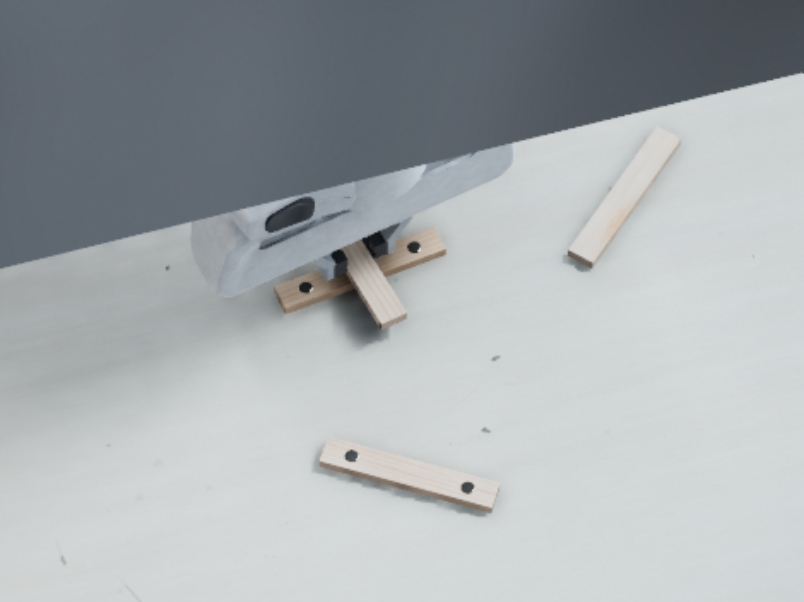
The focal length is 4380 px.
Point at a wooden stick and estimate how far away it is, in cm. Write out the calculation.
Position in the image: (382, 471)
Edges: (323, 451), (495, 498)
Size in pixels = sqrt((495 - 323)^2 + (498 - 451)^2) = 178 px
Real size: about 10.6 cm
Distance = focal length * real size / size in pixels = 4380 * 10.6 / 178 = 260.8 cm
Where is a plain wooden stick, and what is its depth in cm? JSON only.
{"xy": [363, 265], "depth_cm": 264.4}
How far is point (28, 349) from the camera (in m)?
2.648
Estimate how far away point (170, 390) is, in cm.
262.8
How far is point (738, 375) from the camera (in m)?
2.612
